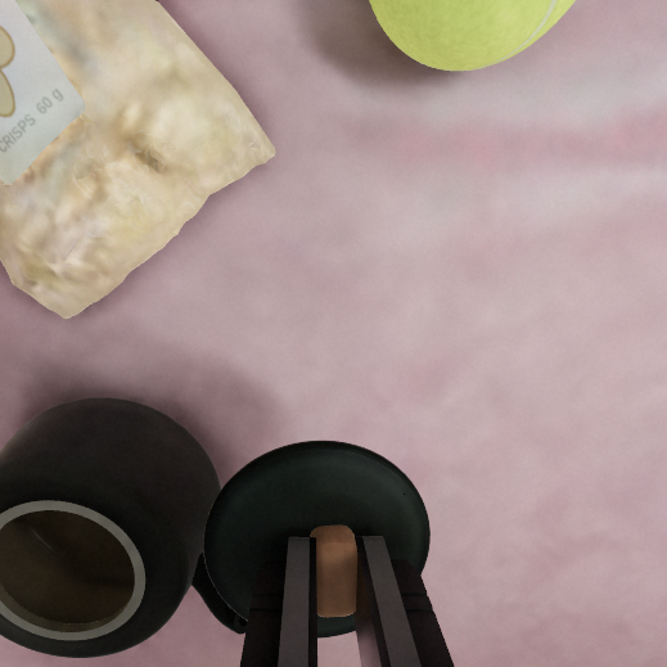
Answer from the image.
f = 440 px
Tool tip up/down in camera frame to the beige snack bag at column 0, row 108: Up
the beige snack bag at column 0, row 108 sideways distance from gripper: Left 0.101 metres
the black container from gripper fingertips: 0.154 metres
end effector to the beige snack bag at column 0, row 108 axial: 0.067 metres
